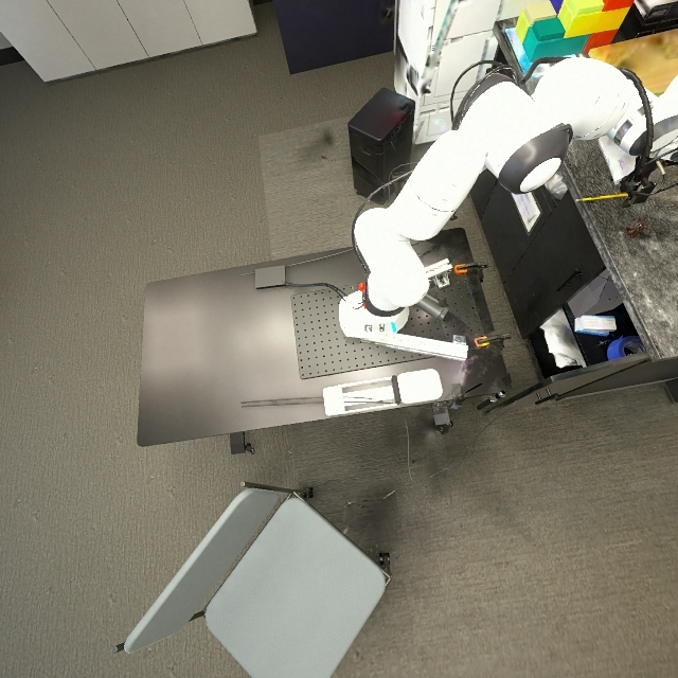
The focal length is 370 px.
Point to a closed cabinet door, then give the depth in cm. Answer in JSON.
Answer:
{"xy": [555, 274], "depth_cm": 143.7}

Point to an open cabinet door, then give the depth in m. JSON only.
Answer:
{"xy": [564, 379], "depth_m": 1.043}

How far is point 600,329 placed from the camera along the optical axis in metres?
1.384

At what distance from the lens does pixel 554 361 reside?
1750 millimetres

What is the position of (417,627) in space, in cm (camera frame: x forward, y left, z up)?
(156.8, -33.9, -123.9)

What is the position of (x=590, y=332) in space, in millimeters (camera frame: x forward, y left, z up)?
(1398, -962, 26)

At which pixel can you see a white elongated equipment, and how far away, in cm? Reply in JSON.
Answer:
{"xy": [427, 386], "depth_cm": 107.9}

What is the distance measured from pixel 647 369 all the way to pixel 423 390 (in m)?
0.825

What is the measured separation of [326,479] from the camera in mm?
1806

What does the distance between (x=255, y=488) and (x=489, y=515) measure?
116.3 cm

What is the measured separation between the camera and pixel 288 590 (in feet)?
4.126

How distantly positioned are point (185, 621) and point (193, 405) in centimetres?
66.4

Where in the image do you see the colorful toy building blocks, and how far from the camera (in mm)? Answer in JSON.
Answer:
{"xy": [548, 40], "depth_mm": 1335}

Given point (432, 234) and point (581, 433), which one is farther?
point (581, 433)

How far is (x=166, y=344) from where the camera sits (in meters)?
1.287

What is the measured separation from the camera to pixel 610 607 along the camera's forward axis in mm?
1517

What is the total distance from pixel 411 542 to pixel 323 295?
122.3 centimetres

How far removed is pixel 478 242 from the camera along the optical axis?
84.28 inches

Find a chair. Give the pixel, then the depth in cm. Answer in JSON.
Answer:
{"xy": [266, 625], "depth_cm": 123.1}

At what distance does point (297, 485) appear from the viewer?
1.811m

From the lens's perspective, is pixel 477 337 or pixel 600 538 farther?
pixel 600 538

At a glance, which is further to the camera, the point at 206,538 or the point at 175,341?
the point at 175,341
